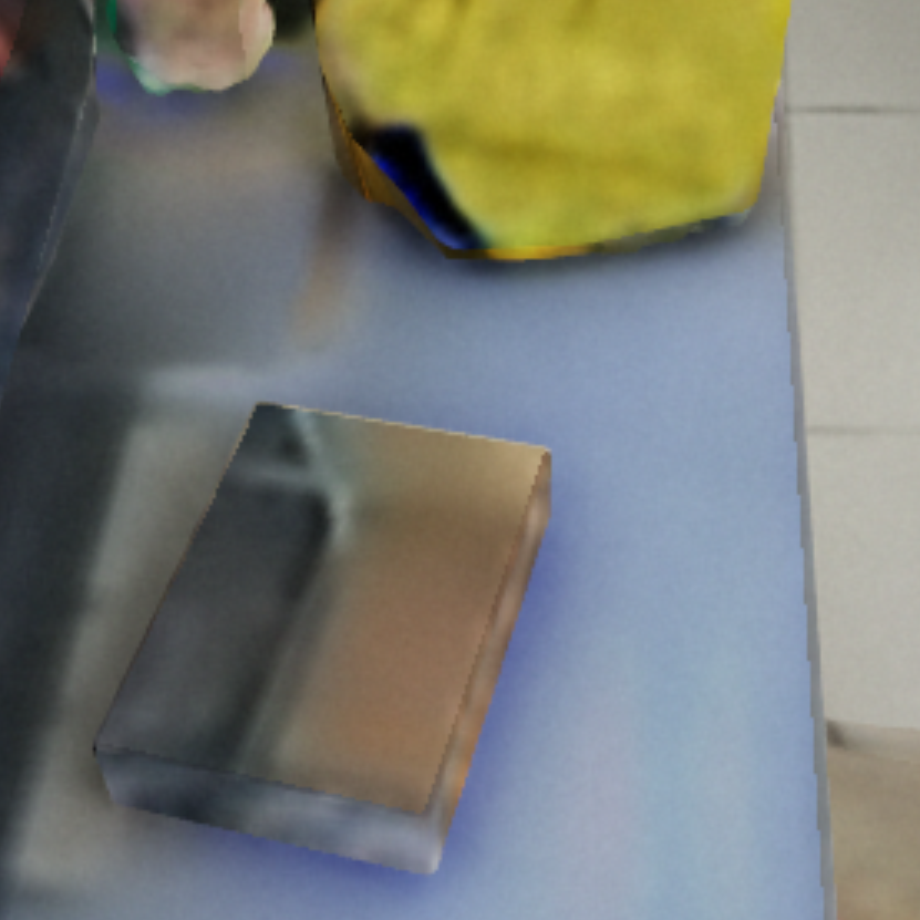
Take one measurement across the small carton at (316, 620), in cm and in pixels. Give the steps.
True size ≈ 5.9 cm
Opposite edges: (172, 574), (497, 679)
Apparent size = √((497 - 172)² + (679 - 574)²) = 342 px
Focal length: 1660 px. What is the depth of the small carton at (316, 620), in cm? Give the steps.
Depth = focal length · true size / apparent size = 1660 · 5.9 / 342 = 28.6 cm
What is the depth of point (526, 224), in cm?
35.0
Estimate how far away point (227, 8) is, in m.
0.378
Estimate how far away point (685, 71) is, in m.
0.355
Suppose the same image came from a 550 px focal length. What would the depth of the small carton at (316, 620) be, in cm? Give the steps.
Depth = focal length · true size / apparent size = 550 · 5.9 / 342 = 9.5 cm
